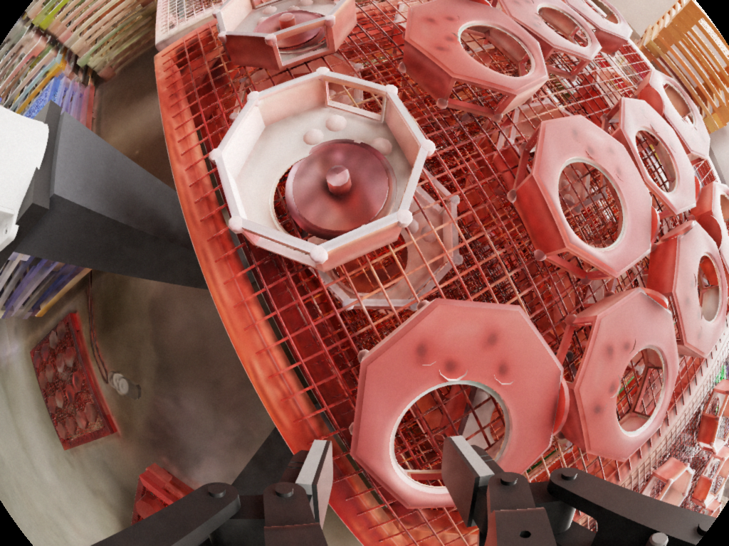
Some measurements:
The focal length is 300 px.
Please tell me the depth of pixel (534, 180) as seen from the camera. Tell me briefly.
Looks like 15.2 cm.

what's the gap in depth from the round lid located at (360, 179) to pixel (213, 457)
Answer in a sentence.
Depth difference is 72.0 cm.

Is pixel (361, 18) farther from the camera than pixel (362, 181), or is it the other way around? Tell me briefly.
Pixel (361, 18).

